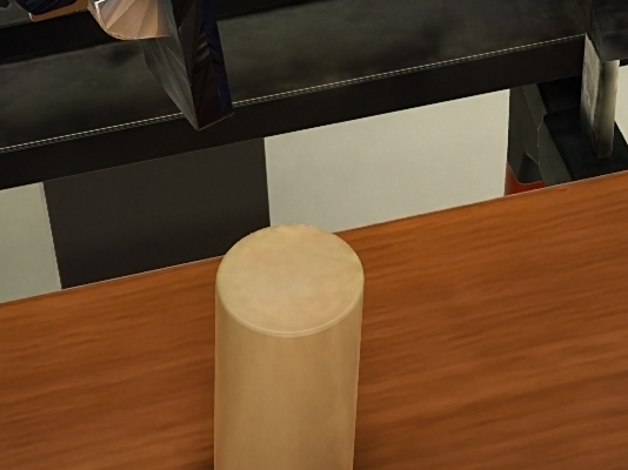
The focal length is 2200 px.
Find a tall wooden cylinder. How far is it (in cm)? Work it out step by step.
Position in the image: (301, 311)
Endpoints: (215, 346), (359, 348)
Apparent span = √((359 − 215)² + (348 − 346)²) = 144 px
Physical span ≈ 3.1 cm
Depth = focal length × physical span / apparent span = 2200 × 3.1 / 144 = 47.4 cm
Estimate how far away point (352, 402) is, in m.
0.477
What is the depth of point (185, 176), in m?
0.773
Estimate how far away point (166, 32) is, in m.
0.373
